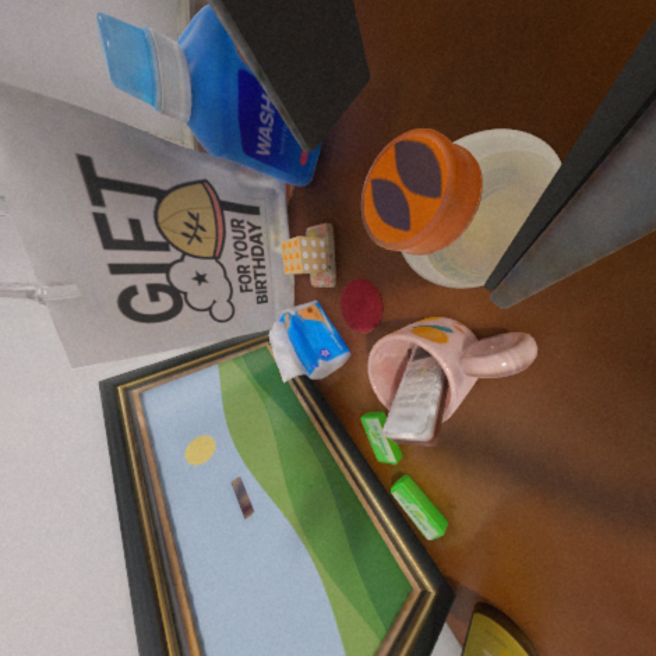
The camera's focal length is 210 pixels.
farther item, the tissue pack at (302, 348) vs the pink mug at (498, 353) = tissue pack
real distance the tissue pack at (302, 348) to the pink mug at (498, 353) (m) = 0.275
point (143, 147) → point (105, 297) length (m) = 0.214
distance from point (355, 511) to point (392, 563) (m) = 0.090
point (330, 645) distance from point (261, 567) (m) = 0.128
point (355, 511) depth value (m) = 0.377
camera-to-point (330, 645) distance (m) = 0.281
lens-to-point (105, 297) distance (m) = 0.315
